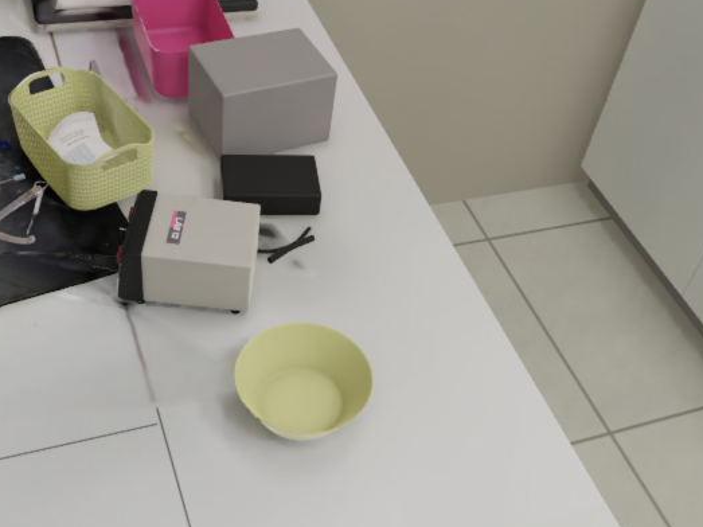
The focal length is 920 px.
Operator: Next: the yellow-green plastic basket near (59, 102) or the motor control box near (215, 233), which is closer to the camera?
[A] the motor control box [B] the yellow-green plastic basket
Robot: [A]
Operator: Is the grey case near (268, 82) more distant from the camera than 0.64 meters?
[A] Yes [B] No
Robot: [A]
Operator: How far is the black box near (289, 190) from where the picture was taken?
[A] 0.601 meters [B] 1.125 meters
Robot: [B]
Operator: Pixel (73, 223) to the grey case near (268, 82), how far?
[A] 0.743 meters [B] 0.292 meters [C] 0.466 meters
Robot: [B]
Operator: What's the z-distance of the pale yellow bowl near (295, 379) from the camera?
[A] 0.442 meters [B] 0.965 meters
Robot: [B]
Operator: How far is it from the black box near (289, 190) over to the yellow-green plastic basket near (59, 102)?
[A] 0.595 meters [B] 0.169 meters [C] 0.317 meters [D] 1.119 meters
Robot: [C]
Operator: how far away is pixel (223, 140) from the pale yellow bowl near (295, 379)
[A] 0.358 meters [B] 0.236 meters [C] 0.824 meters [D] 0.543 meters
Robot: [A]
